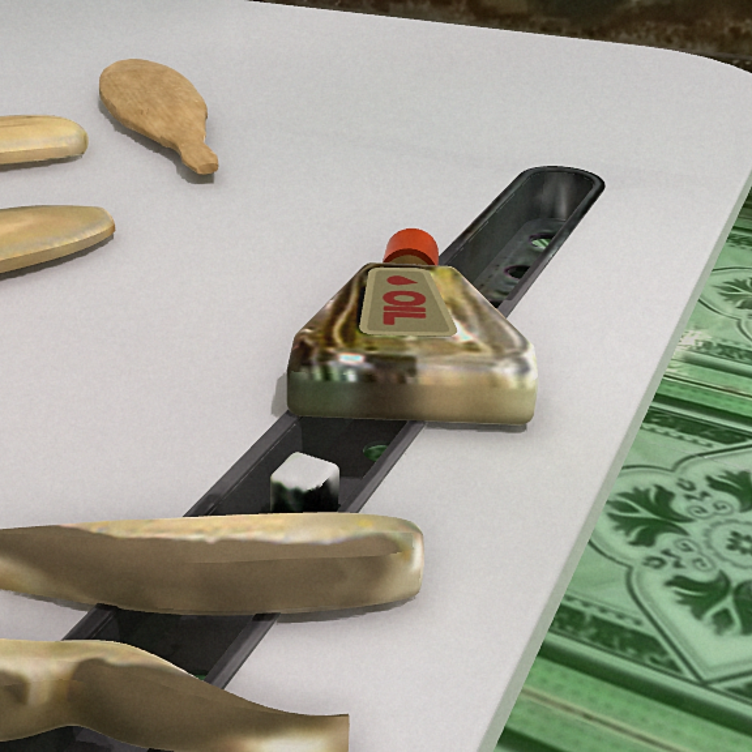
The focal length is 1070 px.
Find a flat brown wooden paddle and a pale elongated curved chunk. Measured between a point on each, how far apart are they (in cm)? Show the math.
Flat brown wooden paddle: at (161, 98), depth ≈ 32.2 cm
Pale elongated curved chunk: at (264, 562), depth ≈ 13.8 cm
Offset in the image plane ≈ 11.3 cm
Depth offset = 32.2 - 13.8 = 18.4 cm
Straight-line distance = √(offset in the image plane² + depth offset²) = √(11.3² + 18.4²) = 21.6 cm
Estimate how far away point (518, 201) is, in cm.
28.2
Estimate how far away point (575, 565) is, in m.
0.165
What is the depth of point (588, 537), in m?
0.171
